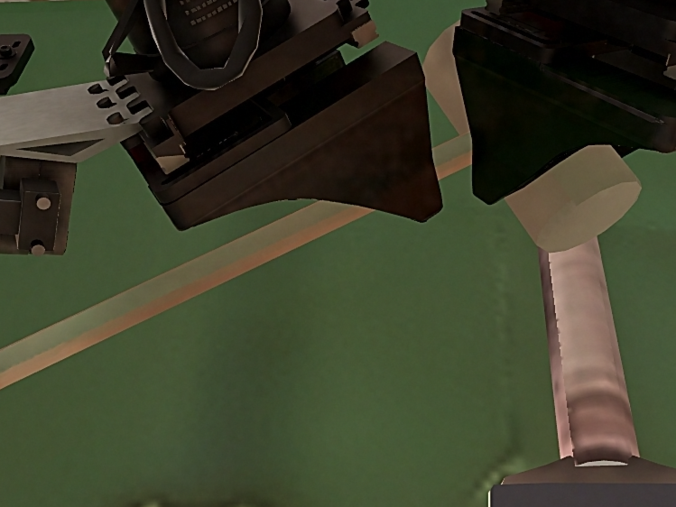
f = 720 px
If I'm looking through this camera, how far away is the mallet near <144, 302>?
Answer:
286 millimetres
If I'm looking through this camera, how far away is pixel <594, 281>?
Answer:
382 millimetres
I need to know if pixel <252, 27> is closer than 450 millimetres to the camera. Reply YES or NO.
Answer:
YES
Tell me which of pixel <124, 126> and pixel <213, 266> sits nearer to the lens.
Answer:
pixel <124, 126>
Need to know how much deeper pixel <643, 69> is than pixel <181, 177>.
Answer:
69 millimetres
Does pixel <632, 471> lie beyond 700 millimetres of the camera? Reply YES or NO.
Answer:
NO
